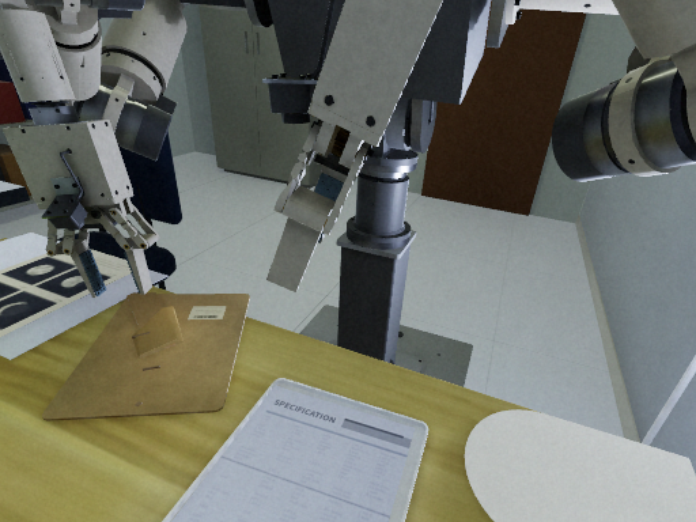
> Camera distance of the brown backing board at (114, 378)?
I'd say 42.8 cm.
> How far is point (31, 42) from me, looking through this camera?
39.4 cm or so.
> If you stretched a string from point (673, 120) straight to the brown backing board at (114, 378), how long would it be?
Best guess: 53.9 cm.
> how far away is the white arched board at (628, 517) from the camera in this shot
I'd estimate 30.4 cm.
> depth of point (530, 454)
Around 35.5 cm.
